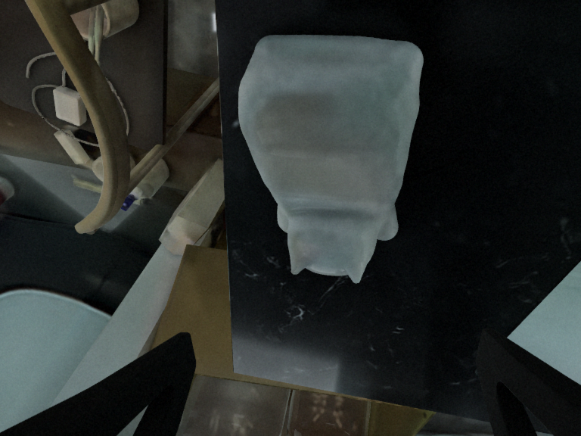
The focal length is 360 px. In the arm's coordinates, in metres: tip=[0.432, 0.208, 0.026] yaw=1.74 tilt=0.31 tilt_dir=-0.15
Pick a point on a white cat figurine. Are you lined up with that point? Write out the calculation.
White cat figurine: at (342, 166)
Spot straight below the gripper: (357, 177)
Gap right in the image ≈ -0.007 m
Gap up in the image ≈ 0.010 m
Image right, in the arm's axes = (cos(yaw), sin(yaw)) = (cos(1.74), sin(1.74)) = (-0.168, 0.986)
Image up, in the arm's axes = (-sin(yaw), cos(yaw)) = (-0.986, -0.168)
Move = gap right * image right + gap up * image up = -0.007 * (-0.168, 0.986) + 0.010 * (-0.986, -0.168) = (-0.009, -0.009) m
Goal = tip + move = (0.432, 0.208) + (-0.009, -0.009) = (0.423, 0.199) m
Length of the move = sqrt((-0.009)^2 + (-0.009)^2) = 0.013 m
Lined up (within 0.02 m)? 0.013 < 0.02, so yes
